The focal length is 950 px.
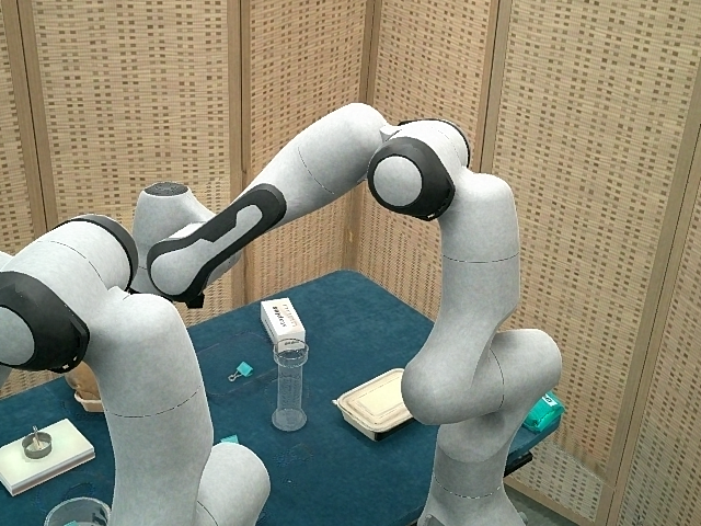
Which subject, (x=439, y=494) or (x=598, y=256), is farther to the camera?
(x=598, y=256)

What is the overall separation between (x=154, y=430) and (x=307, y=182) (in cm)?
47.9

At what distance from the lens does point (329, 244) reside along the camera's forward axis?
8.971ft

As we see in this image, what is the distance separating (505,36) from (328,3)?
454mm

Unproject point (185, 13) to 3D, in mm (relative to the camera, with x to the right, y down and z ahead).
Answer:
(-358, -541, 2065)

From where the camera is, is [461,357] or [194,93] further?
[194,93]

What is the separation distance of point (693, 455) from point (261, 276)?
114.4 cm

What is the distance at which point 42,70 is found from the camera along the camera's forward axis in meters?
2.07

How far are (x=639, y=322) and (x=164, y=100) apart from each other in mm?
1207

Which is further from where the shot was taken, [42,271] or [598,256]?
[598,256]

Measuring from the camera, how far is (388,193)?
125.2 cm

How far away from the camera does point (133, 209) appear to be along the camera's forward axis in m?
2.28

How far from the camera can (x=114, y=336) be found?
968 mm

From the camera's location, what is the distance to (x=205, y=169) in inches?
89.09

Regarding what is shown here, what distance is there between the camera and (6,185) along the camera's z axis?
2.16 meters

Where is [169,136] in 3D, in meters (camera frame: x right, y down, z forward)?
(-0.420, -0.293, 2.203)

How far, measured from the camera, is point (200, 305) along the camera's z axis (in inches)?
62.57
